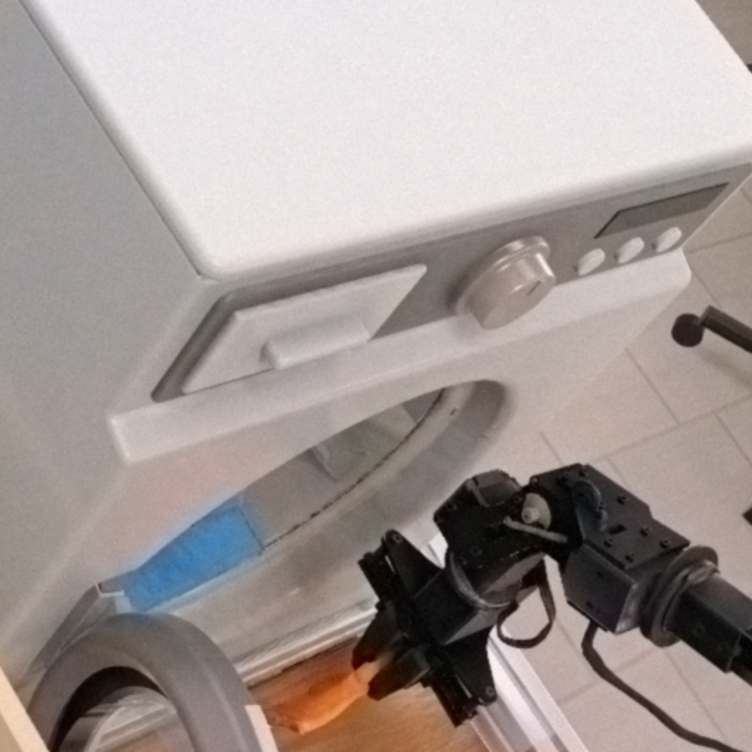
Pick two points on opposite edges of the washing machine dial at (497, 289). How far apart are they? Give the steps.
Real size ≈ 4.6 cm
Edge pixels: (460, 315), (548, 256)
Apparent size = sqrt((548 - 460)^2 + (315 - 256)^2) = 106 px
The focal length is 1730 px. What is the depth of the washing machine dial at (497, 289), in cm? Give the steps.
Depth = focal length * real size / apparent size = 1730 * 4.6 / 106 = 75.1 cm
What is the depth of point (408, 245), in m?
0.675
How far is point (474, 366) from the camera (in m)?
0.806
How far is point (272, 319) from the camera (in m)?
0.636
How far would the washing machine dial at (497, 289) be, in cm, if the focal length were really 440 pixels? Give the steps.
Depth = focal length * real size / apparent size = 440 * 4.6 / 106 = 19.1 cm
